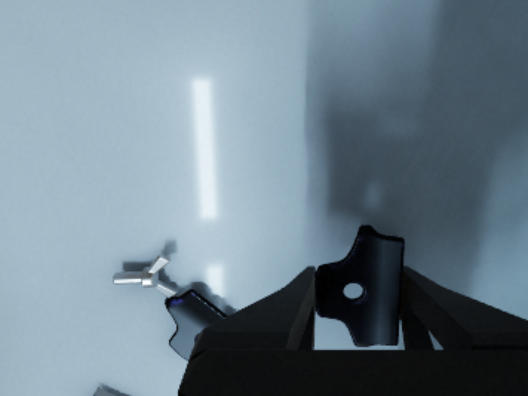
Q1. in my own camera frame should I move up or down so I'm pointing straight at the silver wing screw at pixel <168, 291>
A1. down

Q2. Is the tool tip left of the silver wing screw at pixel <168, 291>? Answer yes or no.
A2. No

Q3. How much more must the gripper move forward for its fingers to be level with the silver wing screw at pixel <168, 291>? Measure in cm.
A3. 2.2

